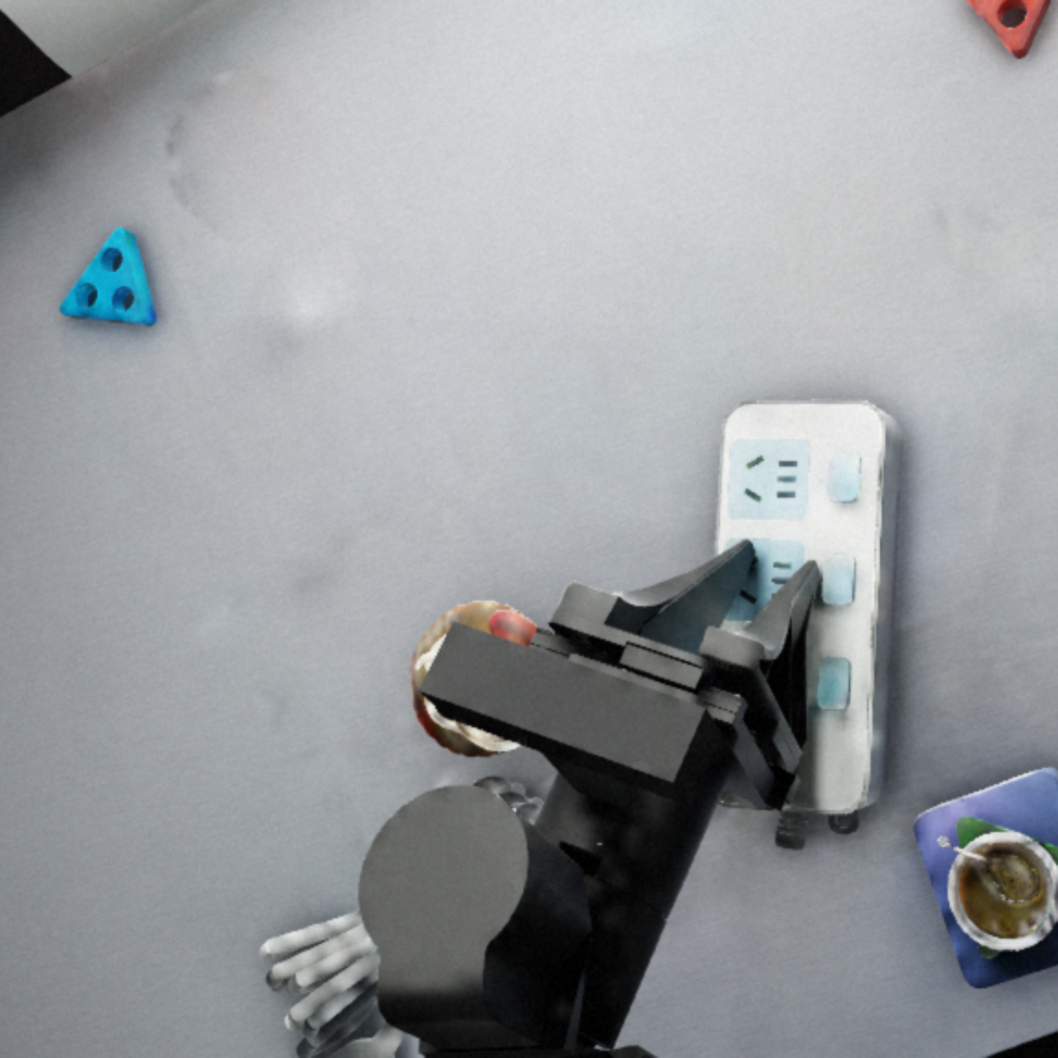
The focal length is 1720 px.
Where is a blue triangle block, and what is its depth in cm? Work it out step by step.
Location: (144, 315)
Edge pixels: (106, 321), (116, 227)
Span in pixels = √((116 - 106)² + (321 - 227)²) = 95 px
Physical span ≈ 4.7 cm
Distance = focal length × physical span / span in pixels = 1720 × 4.7 / 95 = 85.1 cm
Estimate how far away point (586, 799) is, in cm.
58.9
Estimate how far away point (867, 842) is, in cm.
71.0
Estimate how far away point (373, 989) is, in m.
0.75
